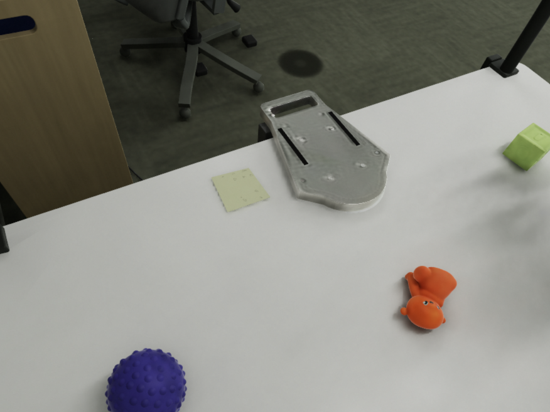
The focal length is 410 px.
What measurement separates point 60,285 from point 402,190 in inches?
22.13

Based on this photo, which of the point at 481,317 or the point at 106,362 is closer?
the point at 106,362

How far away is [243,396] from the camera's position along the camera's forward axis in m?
0.497

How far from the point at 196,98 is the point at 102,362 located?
1.568 meters

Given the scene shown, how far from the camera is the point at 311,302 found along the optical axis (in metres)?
0.578

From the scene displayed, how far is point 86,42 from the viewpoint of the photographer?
2.616 feet

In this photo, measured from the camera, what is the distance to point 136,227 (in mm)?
621

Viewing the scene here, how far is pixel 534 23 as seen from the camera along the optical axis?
0.847 m

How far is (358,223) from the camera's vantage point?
66.6cm

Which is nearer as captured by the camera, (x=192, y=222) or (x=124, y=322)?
(x=124, y=322)

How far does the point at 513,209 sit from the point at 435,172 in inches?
5.65

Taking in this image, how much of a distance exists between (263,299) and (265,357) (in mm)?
81

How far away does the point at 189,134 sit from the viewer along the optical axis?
176.0 centimetres

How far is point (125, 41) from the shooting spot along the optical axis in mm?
1956

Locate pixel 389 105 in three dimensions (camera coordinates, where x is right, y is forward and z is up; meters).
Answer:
(0.235, 0.847, 0.206)

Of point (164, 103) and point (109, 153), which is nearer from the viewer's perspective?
point (109, 153)

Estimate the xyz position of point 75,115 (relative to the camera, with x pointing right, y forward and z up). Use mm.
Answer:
(-446, 903, 203)
